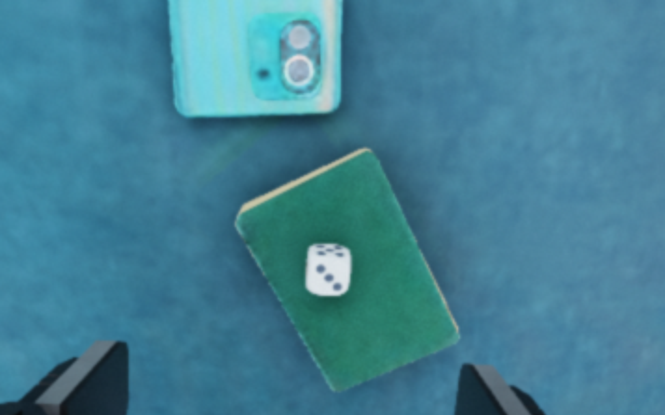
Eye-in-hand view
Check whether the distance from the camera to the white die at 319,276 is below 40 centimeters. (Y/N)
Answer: Y
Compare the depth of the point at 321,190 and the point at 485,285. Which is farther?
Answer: the point at 485,285
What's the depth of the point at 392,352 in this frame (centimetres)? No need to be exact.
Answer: 27 centimeters
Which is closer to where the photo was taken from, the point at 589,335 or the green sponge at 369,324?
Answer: the green sponge at 369,324
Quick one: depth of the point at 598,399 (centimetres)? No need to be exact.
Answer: 32 centimeters
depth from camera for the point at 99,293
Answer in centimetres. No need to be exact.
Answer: 28 centimeters
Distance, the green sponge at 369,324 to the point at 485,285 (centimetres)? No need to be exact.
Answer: 7 centimeters
